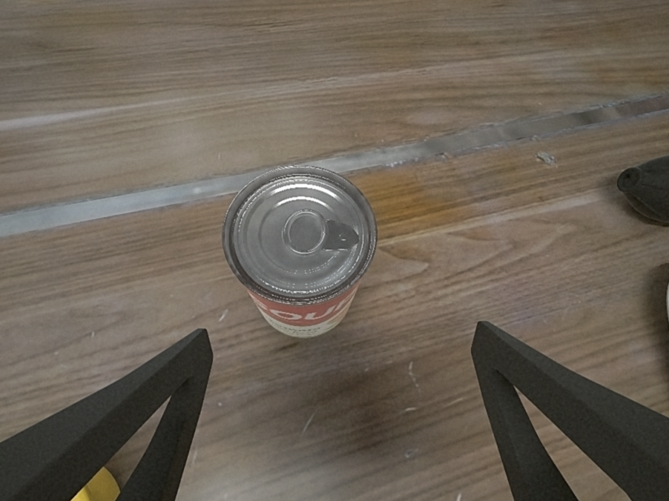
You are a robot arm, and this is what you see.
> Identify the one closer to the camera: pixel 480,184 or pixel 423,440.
Pixel 423,440
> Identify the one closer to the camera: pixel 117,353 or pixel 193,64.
Pixel 117,353
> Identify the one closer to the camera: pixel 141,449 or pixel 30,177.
Pixel 141,449
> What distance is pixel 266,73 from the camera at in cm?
About 32.2 centimeters
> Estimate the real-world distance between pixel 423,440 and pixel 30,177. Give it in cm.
About 34.4 centimeters
